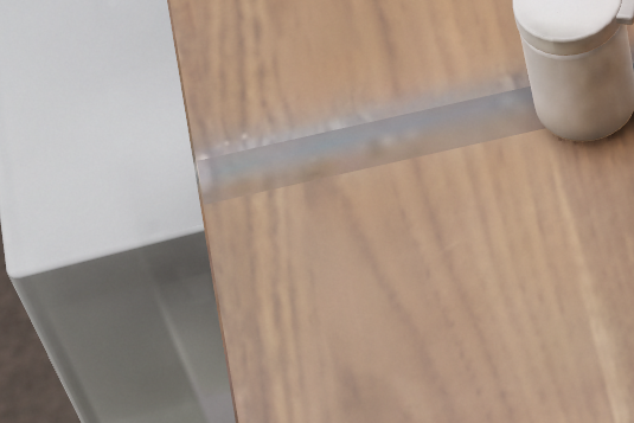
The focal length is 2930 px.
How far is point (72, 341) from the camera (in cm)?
174.3
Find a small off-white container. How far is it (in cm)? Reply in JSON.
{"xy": [569, 95], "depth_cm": 89.8}
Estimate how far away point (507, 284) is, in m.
0.893
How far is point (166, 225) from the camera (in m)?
1.685
